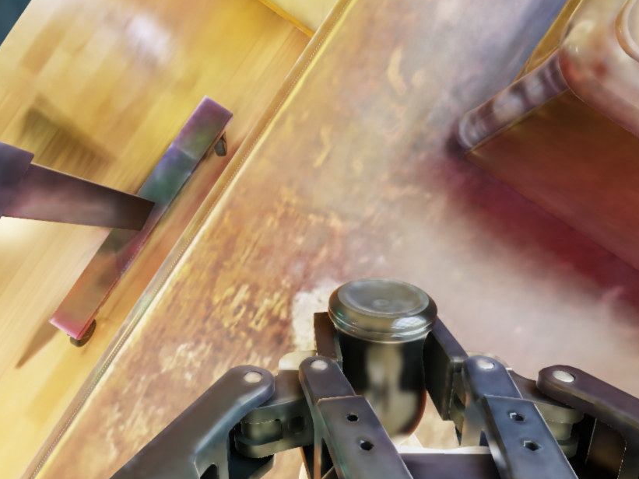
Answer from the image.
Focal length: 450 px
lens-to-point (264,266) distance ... 25.1 centimetres
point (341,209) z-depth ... 25.4 centimetres
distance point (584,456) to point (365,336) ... 6.6 centimetres
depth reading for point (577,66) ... 14.5 centimetres
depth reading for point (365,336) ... 13.8 centimetres
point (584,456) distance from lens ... 12.3 centimetres
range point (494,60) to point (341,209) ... 12.0 centimetres
